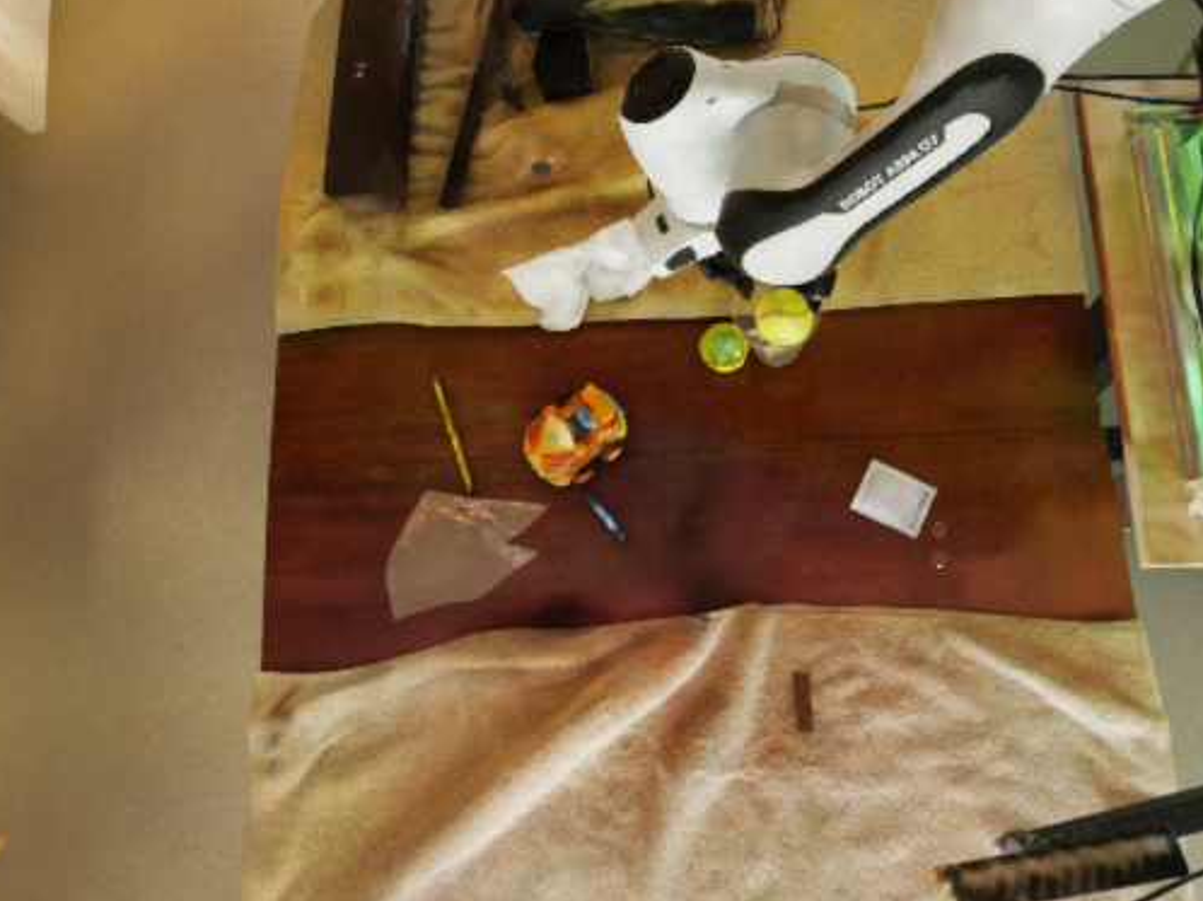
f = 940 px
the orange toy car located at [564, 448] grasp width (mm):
78
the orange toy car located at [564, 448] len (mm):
125
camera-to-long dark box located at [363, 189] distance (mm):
1196
